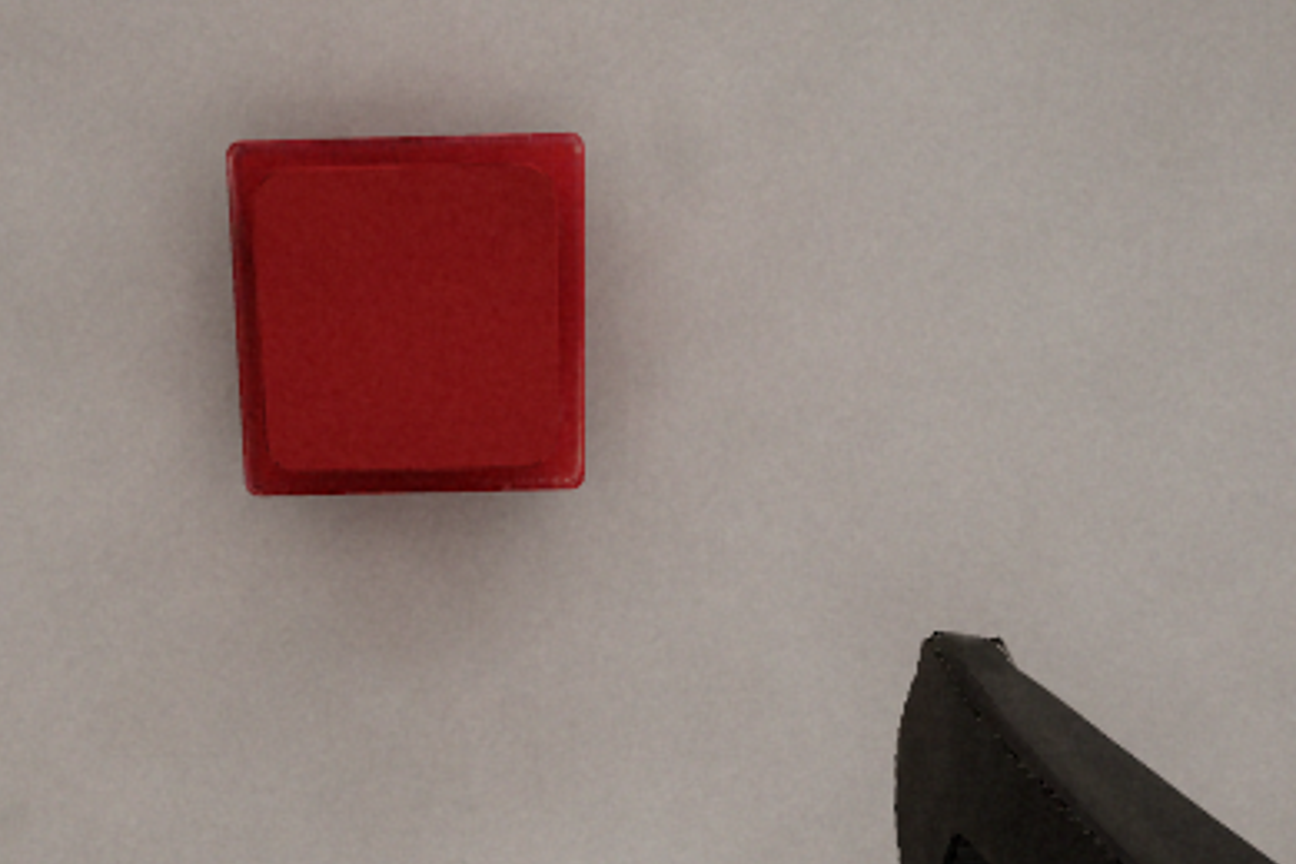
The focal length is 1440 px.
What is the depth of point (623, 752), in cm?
17.7
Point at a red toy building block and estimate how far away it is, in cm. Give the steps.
Location: (390, 300)
Opposite edges: (404, 136), (412, 491)
Size in pixels = sqrt((412 - 404)^2 + (491 - 136)^2) = 355 px
Real size ≈ 3.1 cm
Distance = focal length * real size / size in pixels = 1440 * 3.1 / 355 = 12.6 cm
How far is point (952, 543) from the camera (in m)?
0.17
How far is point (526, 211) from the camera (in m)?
0.12
